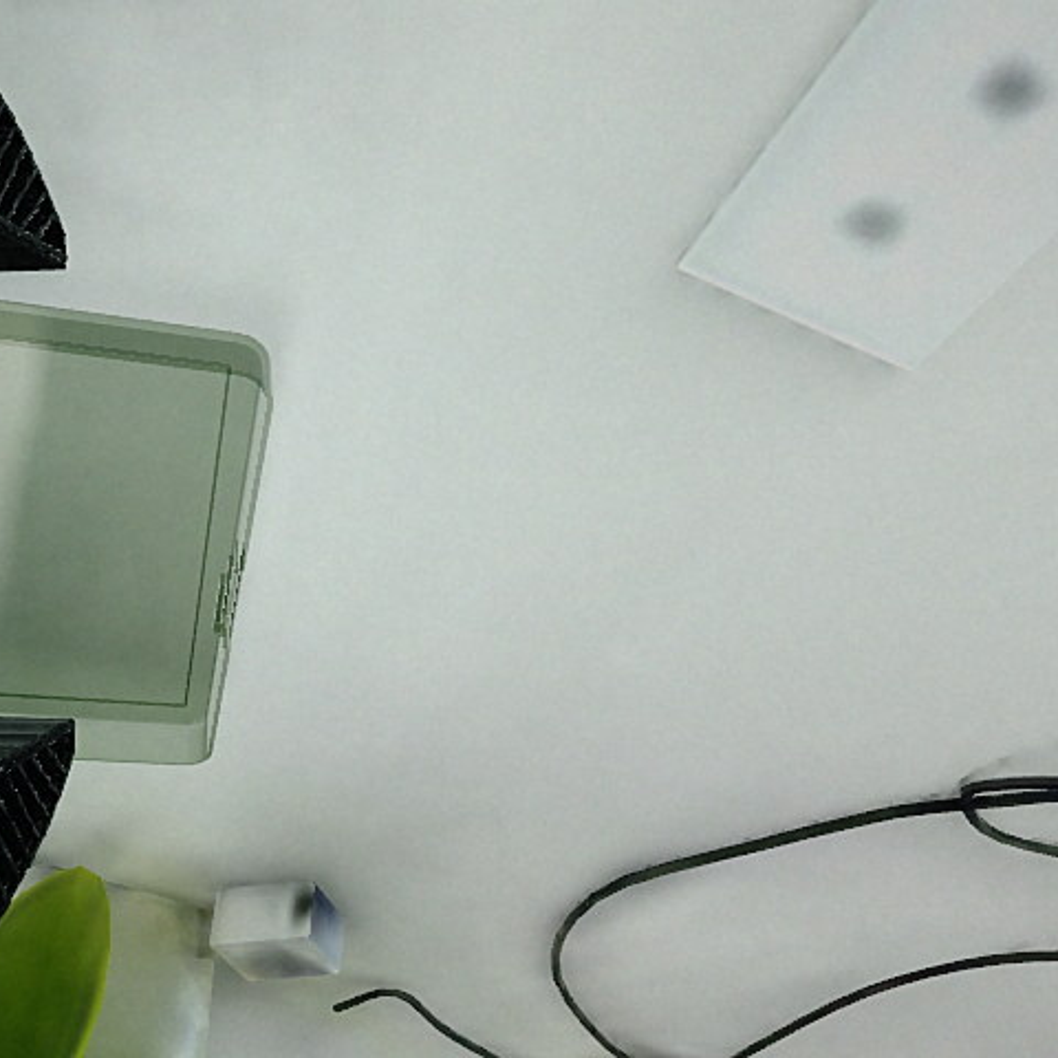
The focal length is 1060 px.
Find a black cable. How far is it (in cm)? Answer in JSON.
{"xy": [699, 858], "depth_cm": 44.0}
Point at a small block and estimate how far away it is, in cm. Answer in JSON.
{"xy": [254, 931], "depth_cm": 45.7}
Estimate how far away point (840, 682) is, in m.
0.35
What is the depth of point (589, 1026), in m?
0.59
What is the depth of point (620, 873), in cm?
45.9
